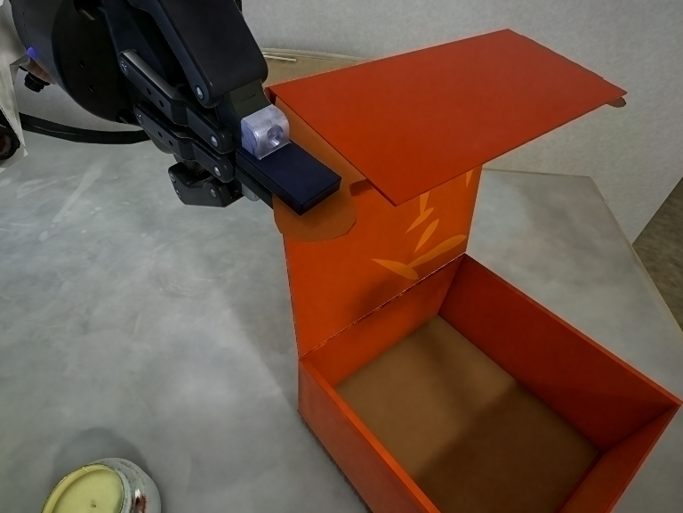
Taking depth into account, what's the distance between the orange box @ 420,139 and the spot at 586,411, in cm?
32.8
Q: distance between the spot at 678,484 and the spot at 316,146, in cm?
43.9
is the spot at 158,180 more distant from the lens than the spot at 48,490
Reply YES or NO.
YES
If you stretched a string from the spot at 158,180 straight to the spot at 605,484, how long would it be, in cm?
66.5
What's the depth to the spot at 586,411, in cm?
37.7
I'm trying to tell which is farther from the camera, the spot at 678,484 or the orange box @ 420,139.
spot at 678,484
How far is the spot at 48,490 away from the spot at 237,251, in cm?
32.2
Depth check: is the spot at 605,484 in front of the spot at 237,251 from the camera's point of view? Reply YES or NO.
YES
